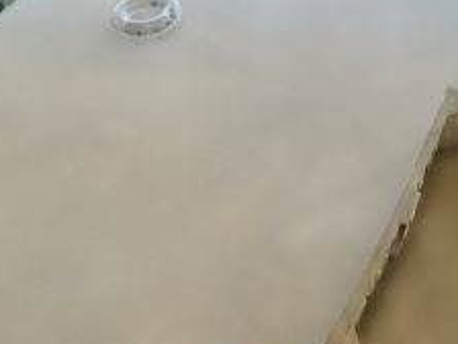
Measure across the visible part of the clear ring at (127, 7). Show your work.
True size ≈ 8.2 cm
Edge pixels: (112, 26), (179, 4)
Size in the image = √((179 − 112)² + (26 − 4)²) = 71 px
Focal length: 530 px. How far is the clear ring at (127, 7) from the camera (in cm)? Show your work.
Depth = focal length × true size / size in the image = 530 × 8.2 / 71 = 61.2 cm
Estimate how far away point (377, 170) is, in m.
0.442
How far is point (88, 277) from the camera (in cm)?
37.9
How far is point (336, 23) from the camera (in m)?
0.595
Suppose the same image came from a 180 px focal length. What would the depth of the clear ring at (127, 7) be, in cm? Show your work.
Depth = focal length × true size / size in the image = 180 × 8.2 / 71 = 20.8 cm
